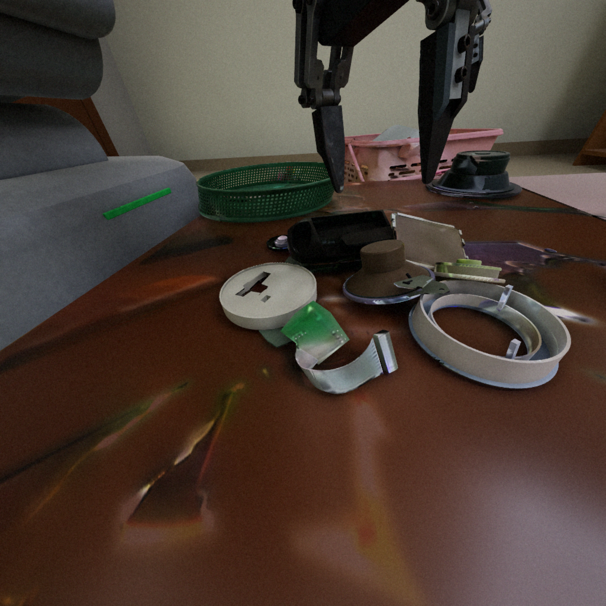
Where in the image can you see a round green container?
[274, 200]

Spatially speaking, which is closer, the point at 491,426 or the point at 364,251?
the point at 491,426

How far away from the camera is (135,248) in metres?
0.378

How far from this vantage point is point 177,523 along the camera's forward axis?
0.290ft

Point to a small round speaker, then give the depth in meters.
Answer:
[382,258], 0.162 meters

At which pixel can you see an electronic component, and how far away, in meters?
(313, 341), 0.140 meters

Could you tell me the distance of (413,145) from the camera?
1.826ft

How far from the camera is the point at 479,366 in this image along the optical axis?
121 mm

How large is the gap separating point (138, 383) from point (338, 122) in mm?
235

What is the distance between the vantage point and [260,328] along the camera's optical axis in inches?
6.40

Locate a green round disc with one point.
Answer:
[452,270]

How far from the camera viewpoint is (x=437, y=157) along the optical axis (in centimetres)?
12.4

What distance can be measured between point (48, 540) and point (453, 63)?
25.9cm

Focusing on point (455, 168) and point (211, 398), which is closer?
point (211, 398)

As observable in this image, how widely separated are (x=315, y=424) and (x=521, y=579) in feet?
0.270

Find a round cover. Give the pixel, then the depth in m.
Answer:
(283, 295), 0.179 m

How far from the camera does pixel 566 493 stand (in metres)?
0.088

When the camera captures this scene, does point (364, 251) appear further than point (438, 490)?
Yes

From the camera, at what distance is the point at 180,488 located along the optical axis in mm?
97

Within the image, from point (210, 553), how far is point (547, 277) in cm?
30.1

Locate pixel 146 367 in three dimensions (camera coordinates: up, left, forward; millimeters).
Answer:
(-43, 104, 148)

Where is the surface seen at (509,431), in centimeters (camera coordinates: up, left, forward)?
(-6.1, -9.9, 10.7)
